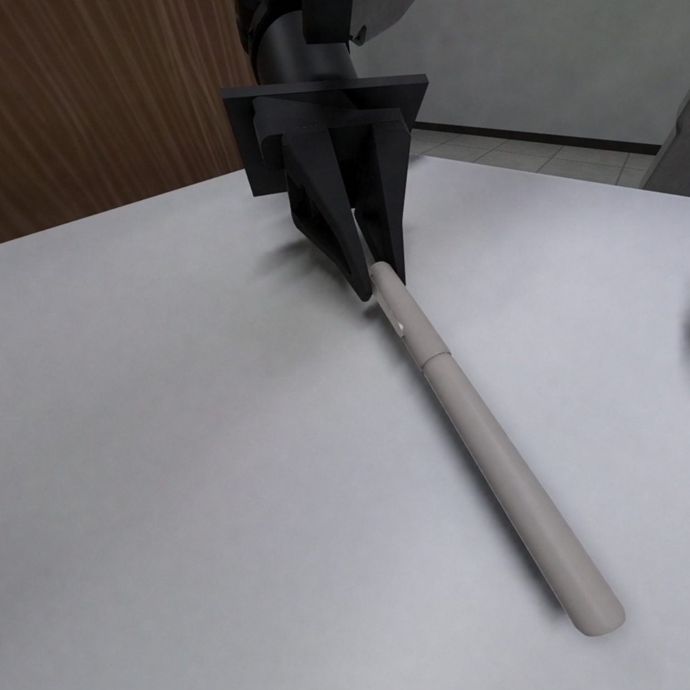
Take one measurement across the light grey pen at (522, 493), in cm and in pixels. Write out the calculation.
Actual span ≈ 1.3 cm
Edge pixels: (502, 507), (540, 482)
Span in pixels = √((540 - 502)² + (507 - 482)²) = 45 px
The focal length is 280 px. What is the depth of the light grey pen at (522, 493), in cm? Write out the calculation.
Depth = focal length · actual span / span in pixels = 280 · 1.3 / 45 = 8.1 cm
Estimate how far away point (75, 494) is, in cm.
10.3
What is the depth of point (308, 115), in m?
0.131
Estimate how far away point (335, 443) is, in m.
0.113
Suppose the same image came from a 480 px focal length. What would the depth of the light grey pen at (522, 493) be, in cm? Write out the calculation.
Depth = focal length · actual span / span in pixels = 480 · 1.3 / 45 = 13.9 cm
